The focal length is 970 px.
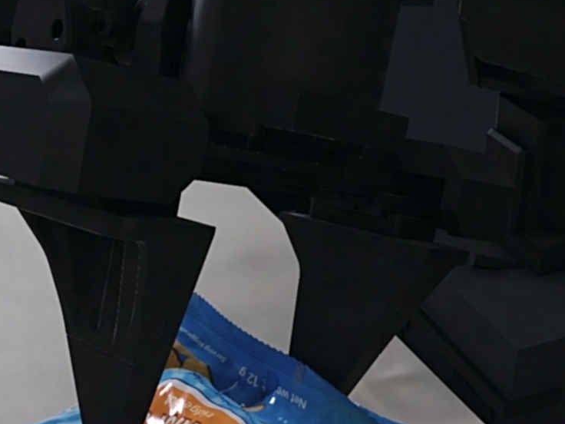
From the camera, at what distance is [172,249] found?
0.218 meters

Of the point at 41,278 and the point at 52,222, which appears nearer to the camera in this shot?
the point at 52,222

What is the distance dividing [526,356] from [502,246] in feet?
0.250

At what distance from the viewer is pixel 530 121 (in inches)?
16.74

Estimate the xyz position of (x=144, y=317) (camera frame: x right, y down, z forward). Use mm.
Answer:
(-32, 24, 224)

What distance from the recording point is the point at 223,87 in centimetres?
25.2

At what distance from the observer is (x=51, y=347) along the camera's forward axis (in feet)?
1.498

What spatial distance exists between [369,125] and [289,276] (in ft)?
0.827

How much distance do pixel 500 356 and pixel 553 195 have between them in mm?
78

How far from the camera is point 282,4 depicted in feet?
0.812

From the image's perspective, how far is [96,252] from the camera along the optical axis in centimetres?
24.3

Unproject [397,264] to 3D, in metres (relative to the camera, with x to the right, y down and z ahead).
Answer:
(0.035, 0.016, 0.300)

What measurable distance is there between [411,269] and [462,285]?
0.484 feet

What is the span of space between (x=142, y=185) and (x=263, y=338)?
0.873ft

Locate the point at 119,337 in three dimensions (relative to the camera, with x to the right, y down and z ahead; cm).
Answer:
(-3.9, 3.0, 23.3)

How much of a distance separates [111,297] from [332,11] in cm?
9.1

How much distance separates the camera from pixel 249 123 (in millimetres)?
249

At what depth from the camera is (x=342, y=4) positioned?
0.820 ft

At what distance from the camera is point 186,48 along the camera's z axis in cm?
26.7
